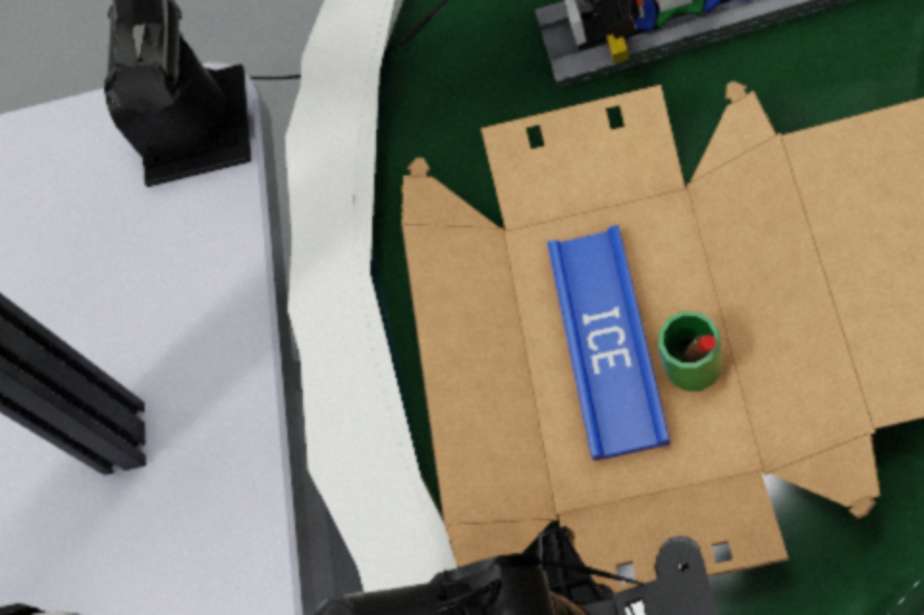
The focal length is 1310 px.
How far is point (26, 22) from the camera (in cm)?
246.1
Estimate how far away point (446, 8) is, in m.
1.266
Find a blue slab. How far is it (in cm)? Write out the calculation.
Position in the image: (598, 280)
Endpoints: (581, 237), (631, 452)
Size in the image = sqrt((631 - 581)**2 + (452 - 237)**2) = 221 px
Actual size ~ 18.9 cm
Depth = focal length * actual size / size in the image = 1310 * 18.9 / 221 = 112.0 cm
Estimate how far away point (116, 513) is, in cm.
111.3
